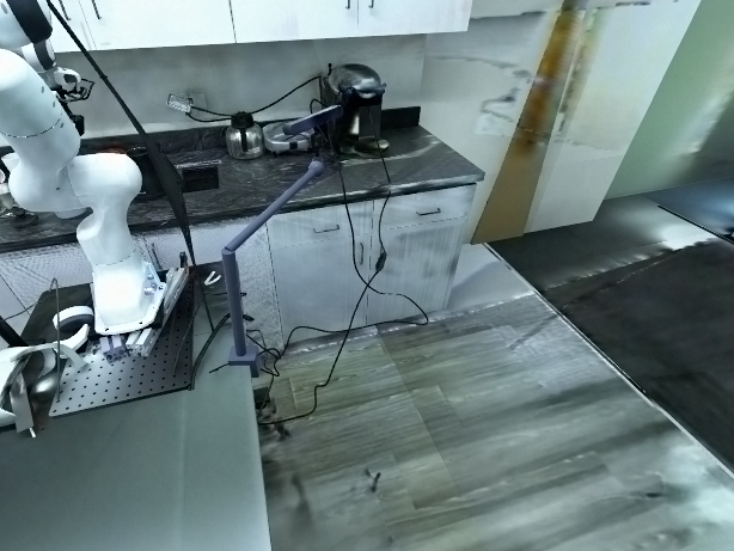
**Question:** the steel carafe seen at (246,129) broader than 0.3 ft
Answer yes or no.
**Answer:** yes

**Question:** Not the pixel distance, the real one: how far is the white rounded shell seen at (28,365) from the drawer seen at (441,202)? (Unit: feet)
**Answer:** ~4.8 ft

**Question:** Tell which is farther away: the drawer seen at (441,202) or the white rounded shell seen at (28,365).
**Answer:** the drawer

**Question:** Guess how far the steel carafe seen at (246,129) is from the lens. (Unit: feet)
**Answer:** ~5.2 ft

